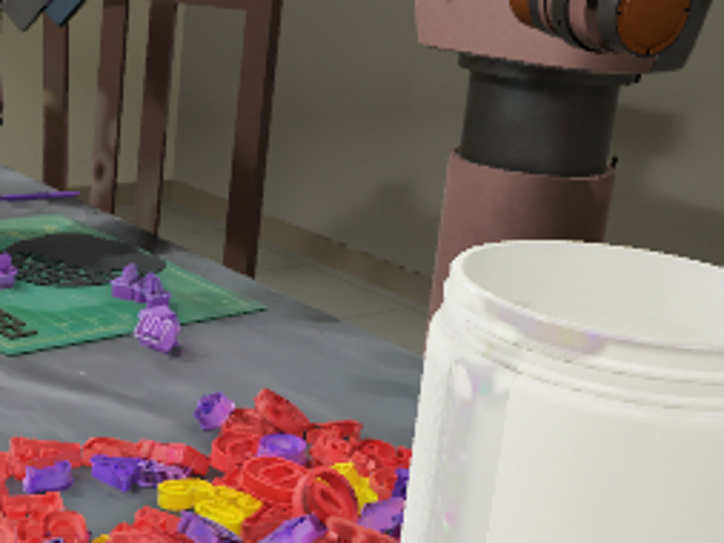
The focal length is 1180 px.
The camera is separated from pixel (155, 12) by 1283 mm.
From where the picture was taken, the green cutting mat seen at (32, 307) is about 822 mm away.
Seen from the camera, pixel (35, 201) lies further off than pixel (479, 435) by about 817 mm.
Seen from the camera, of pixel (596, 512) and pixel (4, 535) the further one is pixel (4, 535).
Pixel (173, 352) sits 778 mm from the camera.
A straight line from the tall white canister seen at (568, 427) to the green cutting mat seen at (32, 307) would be 598 mm long.
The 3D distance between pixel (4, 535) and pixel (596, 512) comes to 293 mm.
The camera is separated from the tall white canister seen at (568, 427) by 296 mm.
